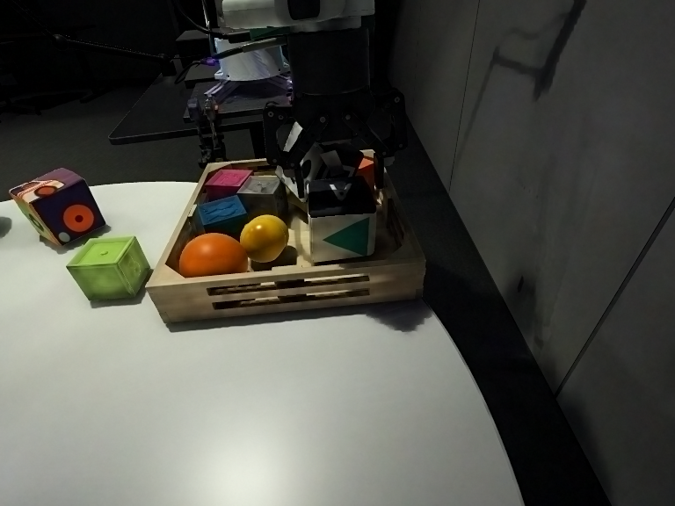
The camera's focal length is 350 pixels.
I need to know which of pixel (351, 53) and the patterned cube near (333, 213) is farther from the camera. -> patterned cube near (333, 213)
Please tell me the depth of the light green cube near (112, 256) as seen from the camera. Report lengths in metres. Just the number. -> 0.397
What's the distance from my viewpoint to the multicoloured toy cube near (52, 215) in metres? Just the number. -> 0.479
Need depth of the orange toy fruit near (214, 249) from the camera. Report lengths in metres. Just the number. -> 0.363
Which has the larger distance to the camera, the small yellow toy fruit near (268, 230) or pixel (28, 475)? -> small yellow toy fruit near (268, 230)
